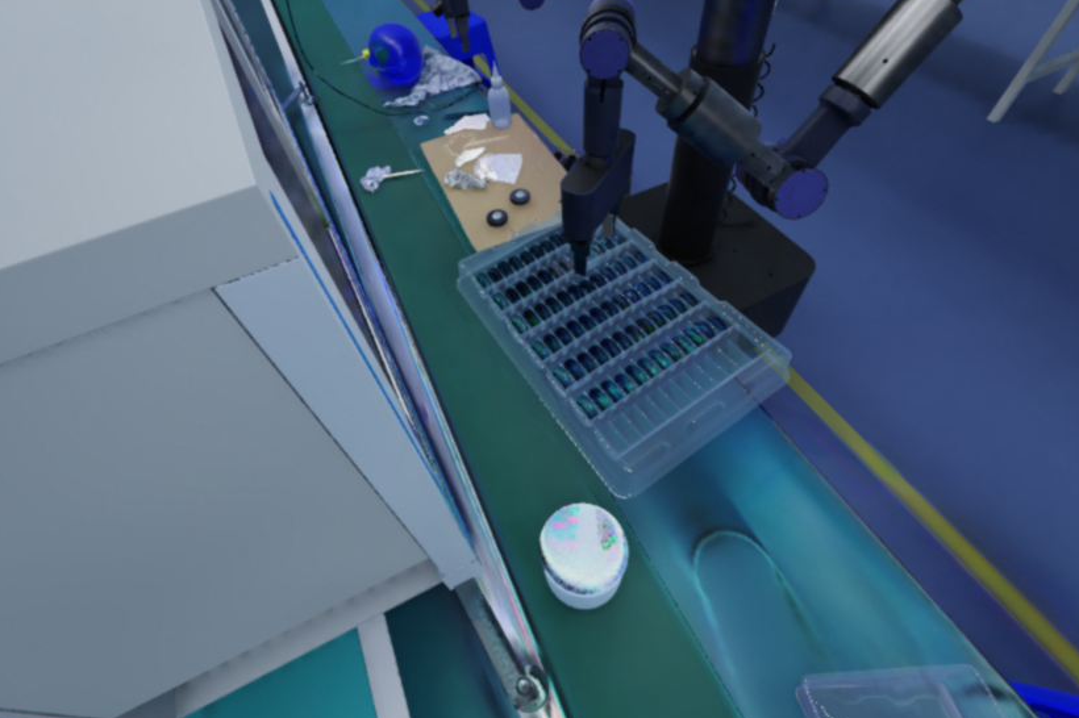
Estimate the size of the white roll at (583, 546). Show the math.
Real size: about 11.7 cm
Opposite edges: (583, 503), (583, 608)
Size in the image = 608 - 503 = 105 px
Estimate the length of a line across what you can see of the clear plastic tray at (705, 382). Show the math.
Real size: about 32.3 cm
Opposite edges: (534, 390), (688, 272)
Size in the image = sqrt((688 - 534)^2 + (390 - 272)^2) = 194 px
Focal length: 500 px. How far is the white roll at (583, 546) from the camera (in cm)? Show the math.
Depth = focal length * real size / size in the image = 500 * 11.7 / 105 = 55.7 cm
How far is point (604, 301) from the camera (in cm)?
83.4
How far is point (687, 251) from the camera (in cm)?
149.2
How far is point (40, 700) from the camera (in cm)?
39.0
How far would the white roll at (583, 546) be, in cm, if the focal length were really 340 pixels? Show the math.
Depth = focal length * real size / size in the image = 340 * 11.7 / 105 = 37.9 cm
